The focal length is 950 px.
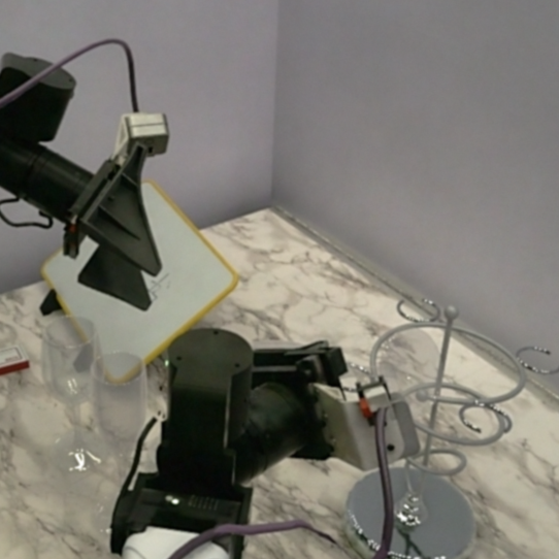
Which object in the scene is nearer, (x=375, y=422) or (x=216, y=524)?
(x=216, y=524)

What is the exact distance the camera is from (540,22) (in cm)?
114.1

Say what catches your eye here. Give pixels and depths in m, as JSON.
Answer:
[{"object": "clear wine glass", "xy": [117, 405], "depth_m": 0.930}, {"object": "silver wine glass rack", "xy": [422, 522], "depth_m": 1.047}]

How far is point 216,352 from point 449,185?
2.588 ft

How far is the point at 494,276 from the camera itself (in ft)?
4.364

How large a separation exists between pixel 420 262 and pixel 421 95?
0.257 meters

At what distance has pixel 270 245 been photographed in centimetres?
155.0

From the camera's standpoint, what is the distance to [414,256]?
1452mm

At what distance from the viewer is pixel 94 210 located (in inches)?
33.24

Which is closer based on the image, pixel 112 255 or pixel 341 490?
pixel 112 255

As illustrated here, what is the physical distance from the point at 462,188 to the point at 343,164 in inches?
9.86

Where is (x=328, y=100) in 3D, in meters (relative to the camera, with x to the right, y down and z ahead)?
(0.077, -0.281, 1.499)

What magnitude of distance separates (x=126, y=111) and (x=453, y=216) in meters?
0.513

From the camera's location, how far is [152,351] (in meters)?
1.206

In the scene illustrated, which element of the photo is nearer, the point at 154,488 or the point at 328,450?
the point at 154,488

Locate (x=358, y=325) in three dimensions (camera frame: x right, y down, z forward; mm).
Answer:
(114, 67, 1383)

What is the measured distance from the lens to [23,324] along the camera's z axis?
1.334 metres

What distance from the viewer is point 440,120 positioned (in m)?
1.320
